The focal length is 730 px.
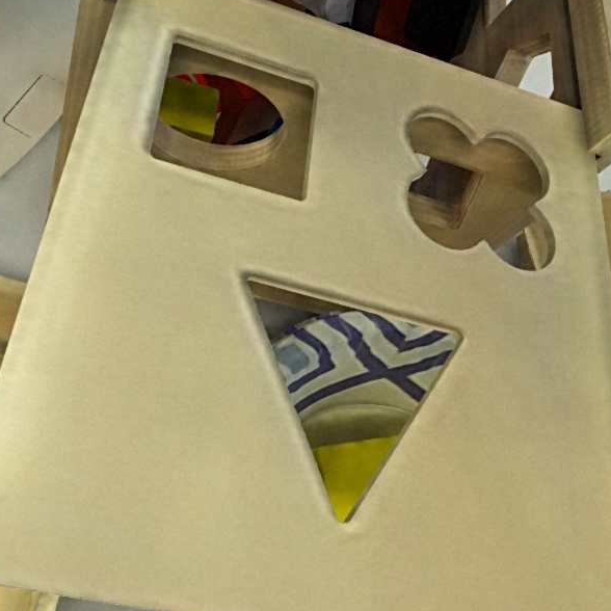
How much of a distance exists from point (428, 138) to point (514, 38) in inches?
2.97

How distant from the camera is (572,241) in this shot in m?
0.175

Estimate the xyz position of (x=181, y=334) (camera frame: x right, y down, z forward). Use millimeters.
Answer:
(-22, 5, 129)

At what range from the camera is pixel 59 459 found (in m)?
0.114

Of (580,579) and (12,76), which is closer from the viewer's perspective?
(580,579)

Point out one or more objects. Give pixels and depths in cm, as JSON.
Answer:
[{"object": "wooden shape sorter cube", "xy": [185, 416], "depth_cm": 12.4}]

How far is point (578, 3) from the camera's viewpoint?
0.208 m

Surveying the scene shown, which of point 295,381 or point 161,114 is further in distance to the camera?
point 295,381

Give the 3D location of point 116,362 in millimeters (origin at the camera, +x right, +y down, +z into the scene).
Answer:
(-32, 10, 123)

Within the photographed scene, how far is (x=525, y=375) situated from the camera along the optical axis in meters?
0.155

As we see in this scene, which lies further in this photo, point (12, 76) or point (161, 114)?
point (12, 76)

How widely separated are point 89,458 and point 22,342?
0.072ft

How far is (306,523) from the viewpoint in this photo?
12.6 cm

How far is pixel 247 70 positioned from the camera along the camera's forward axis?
17.1 cm

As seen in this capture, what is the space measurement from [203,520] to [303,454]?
2.1 centimetres

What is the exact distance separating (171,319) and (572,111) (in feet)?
0.412

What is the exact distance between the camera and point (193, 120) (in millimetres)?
216

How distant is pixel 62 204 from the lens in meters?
0.130
